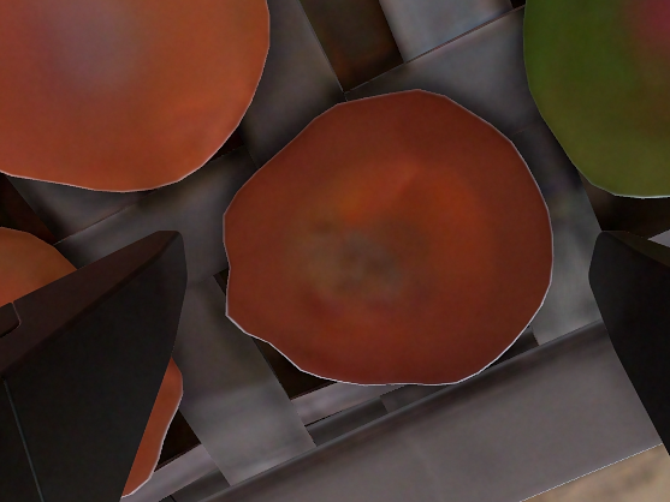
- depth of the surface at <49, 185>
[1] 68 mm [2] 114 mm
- 2
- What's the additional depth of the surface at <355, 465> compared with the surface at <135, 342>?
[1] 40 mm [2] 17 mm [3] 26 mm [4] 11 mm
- 1
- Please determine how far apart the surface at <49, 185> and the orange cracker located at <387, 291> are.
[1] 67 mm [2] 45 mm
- 1
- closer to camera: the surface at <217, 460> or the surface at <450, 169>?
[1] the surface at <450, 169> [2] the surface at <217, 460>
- 1
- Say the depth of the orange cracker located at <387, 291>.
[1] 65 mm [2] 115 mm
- 2
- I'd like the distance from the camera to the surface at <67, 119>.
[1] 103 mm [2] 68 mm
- 1
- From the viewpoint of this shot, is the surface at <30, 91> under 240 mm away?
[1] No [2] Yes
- 2
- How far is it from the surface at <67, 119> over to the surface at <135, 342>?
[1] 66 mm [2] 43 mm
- 2
